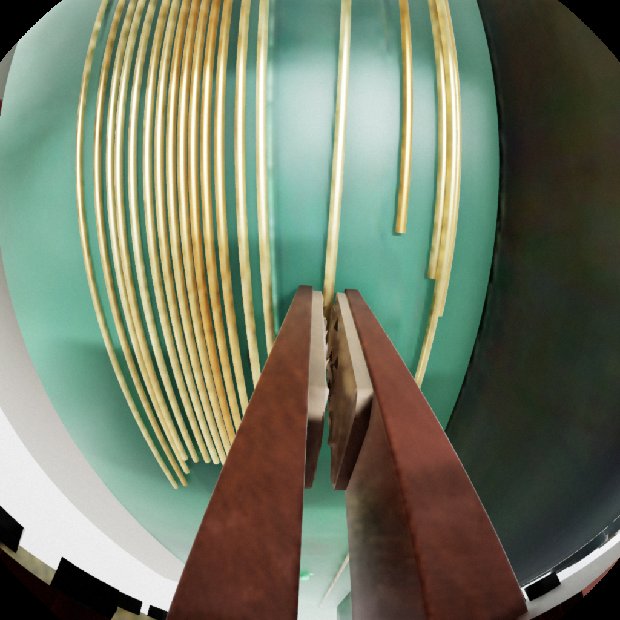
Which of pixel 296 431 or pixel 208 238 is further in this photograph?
pixel 208 238

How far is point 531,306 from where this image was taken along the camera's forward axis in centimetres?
4.6

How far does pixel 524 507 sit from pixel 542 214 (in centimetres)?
6.4

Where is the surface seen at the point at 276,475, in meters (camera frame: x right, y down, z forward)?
(-0.003, 0.013, 0.018)

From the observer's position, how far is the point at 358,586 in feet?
0.07

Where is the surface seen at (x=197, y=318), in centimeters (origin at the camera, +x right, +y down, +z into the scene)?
(-3.0, 0.2, 6.8)

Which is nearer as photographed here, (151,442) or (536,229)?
(536,229)

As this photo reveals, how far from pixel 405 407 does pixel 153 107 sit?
0.272 ft

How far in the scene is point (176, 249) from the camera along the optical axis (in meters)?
0.06

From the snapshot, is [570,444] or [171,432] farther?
[171,432]

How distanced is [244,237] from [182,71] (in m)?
0.05

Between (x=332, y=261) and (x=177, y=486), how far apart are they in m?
0.13

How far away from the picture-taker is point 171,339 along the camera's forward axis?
0.234 ft

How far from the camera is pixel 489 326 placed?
0.06m

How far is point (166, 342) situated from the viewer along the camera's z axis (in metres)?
0.07

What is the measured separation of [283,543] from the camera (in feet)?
0.04

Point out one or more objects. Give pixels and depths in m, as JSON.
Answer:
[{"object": "brass rod", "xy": [341, 98], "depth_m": 0.047}]

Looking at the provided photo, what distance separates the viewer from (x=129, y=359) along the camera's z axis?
7.4 cm
